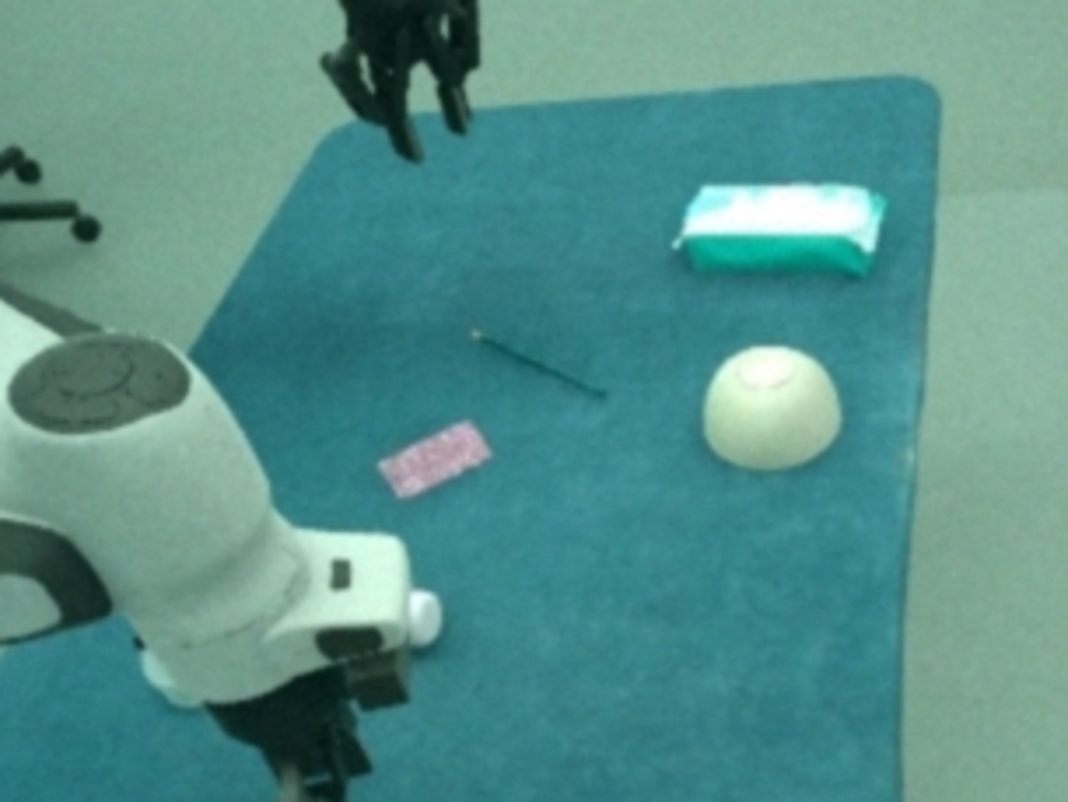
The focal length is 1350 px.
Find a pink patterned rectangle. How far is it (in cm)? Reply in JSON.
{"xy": [453, 457], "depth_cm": 112.3}
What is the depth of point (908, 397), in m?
1.102
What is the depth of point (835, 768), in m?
0.869
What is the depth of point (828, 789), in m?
0.859
